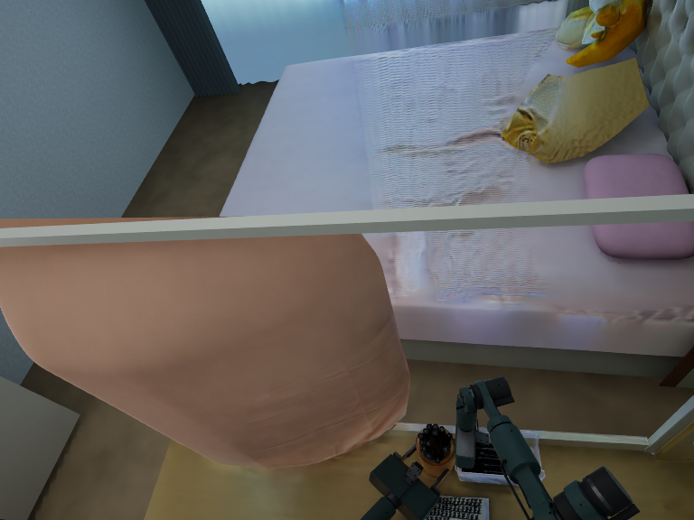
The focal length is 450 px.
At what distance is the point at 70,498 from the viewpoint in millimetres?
2132

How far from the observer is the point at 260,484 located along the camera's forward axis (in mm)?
1260

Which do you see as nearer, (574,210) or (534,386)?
(574,210)

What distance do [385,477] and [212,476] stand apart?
53.5cm

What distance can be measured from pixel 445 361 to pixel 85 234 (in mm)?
1780

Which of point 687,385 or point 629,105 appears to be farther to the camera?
point 629,105

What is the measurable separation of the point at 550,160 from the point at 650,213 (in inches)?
67.65

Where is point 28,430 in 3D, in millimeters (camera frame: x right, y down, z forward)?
(-1455, 778, 2062)

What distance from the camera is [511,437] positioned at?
83.3 centimetres

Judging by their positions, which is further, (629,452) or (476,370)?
(476,370)

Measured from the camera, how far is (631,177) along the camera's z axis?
70.91 inches

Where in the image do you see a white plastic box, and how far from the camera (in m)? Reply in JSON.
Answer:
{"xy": [487, 477], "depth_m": 1.099}

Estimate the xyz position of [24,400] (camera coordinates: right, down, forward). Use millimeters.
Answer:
(-1458, 636, 2043)

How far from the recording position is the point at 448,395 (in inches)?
80.66

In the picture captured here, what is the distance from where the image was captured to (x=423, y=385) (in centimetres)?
210.3

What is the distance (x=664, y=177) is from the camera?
176.8 centimetres

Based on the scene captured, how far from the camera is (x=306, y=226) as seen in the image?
55.8 cm

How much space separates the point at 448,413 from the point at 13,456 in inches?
76.23
